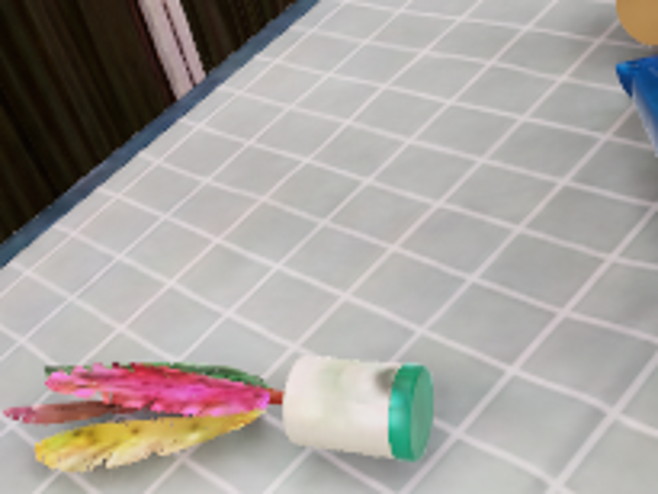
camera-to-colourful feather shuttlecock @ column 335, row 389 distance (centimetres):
36.5
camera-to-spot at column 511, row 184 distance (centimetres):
49.4
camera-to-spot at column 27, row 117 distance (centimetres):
88.3
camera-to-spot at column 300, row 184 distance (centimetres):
53.4
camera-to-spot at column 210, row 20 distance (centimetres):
108.3
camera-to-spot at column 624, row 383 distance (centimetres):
38.4
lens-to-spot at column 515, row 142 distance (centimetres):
51.9
